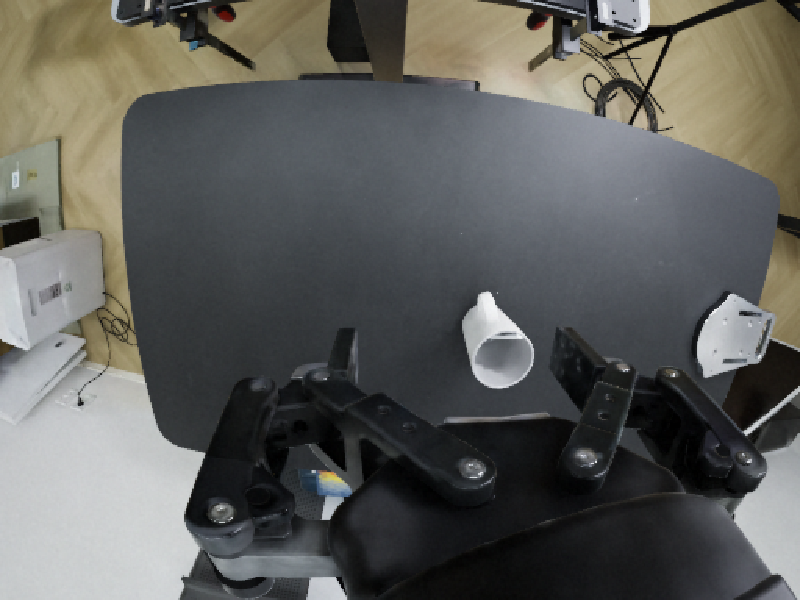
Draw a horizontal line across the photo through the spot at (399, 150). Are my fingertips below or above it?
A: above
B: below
B
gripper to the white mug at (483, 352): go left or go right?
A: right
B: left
A
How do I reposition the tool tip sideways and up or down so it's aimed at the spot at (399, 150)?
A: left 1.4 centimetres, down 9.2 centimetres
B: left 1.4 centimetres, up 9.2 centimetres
B
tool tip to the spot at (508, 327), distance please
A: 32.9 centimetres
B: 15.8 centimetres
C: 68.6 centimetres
A
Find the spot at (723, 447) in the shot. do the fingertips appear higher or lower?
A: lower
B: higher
B
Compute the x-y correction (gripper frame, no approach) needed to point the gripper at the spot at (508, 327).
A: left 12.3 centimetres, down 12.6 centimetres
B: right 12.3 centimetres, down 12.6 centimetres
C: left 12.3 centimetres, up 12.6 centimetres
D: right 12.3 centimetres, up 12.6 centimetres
B
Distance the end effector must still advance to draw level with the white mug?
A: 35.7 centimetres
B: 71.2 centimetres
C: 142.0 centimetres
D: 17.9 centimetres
A
